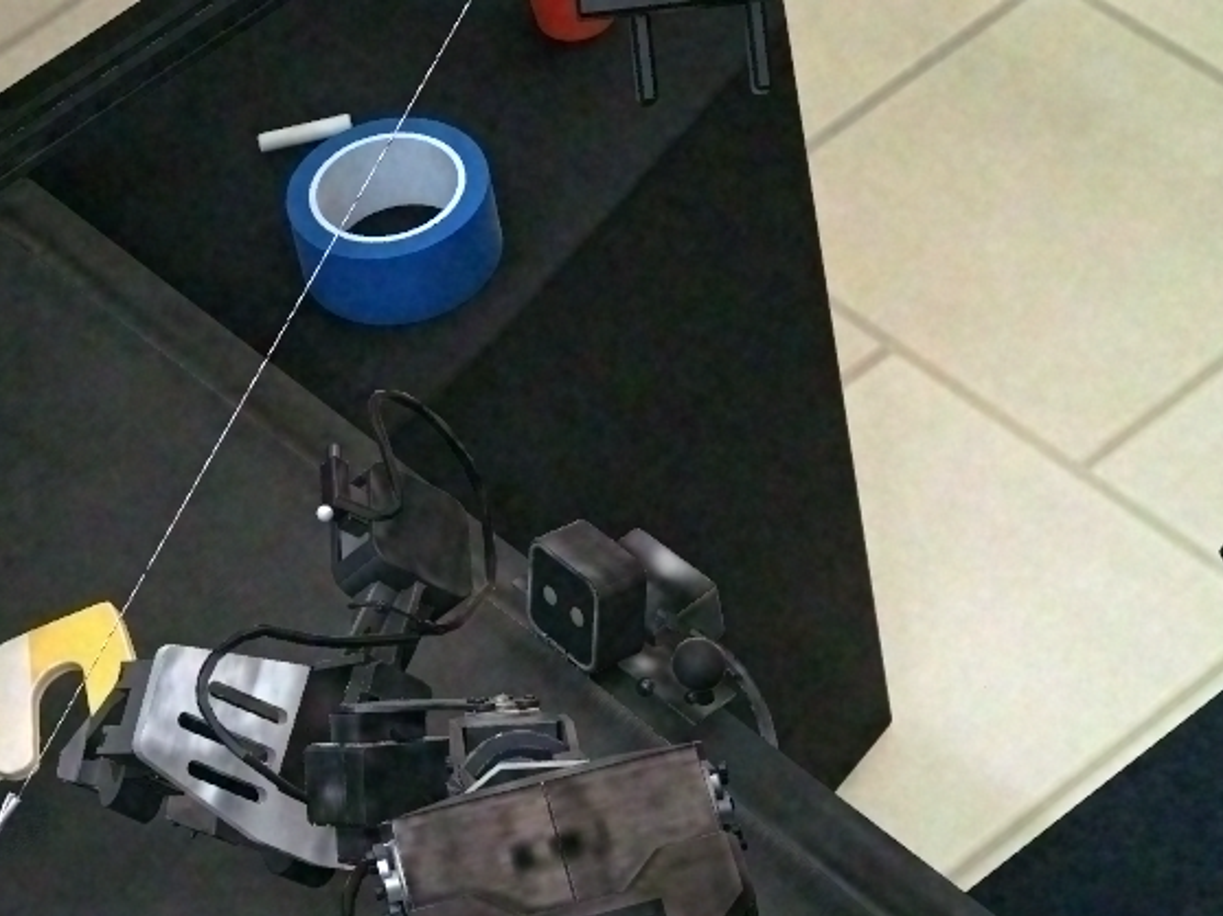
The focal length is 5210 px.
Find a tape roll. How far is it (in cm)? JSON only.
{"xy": [432, 156], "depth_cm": 261.1}
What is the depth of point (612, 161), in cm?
264.3
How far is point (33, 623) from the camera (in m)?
2.210
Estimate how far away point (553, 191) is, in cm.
263.4
